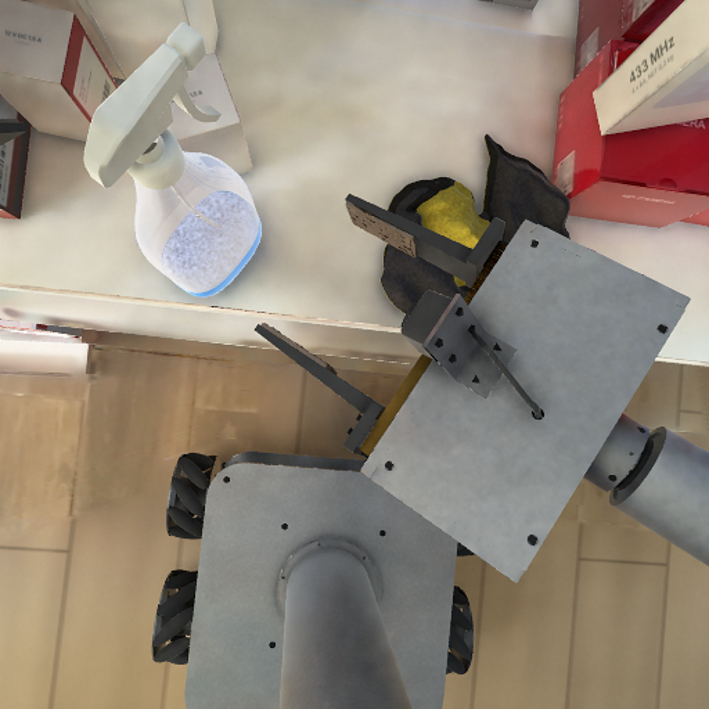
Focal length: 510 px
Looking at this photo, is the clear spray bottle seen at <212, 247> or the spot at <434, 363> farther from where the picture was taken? the clear spray bottle seen at <212, 247>
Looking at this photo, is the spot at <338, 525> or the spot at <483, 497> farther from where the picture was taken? the spot at <338, 525>
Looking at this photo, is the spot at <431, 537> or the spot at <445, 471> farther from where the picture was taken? the spot at <431, 537>
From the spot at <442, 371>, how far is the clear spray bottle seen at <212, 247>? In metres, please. 0.204 m
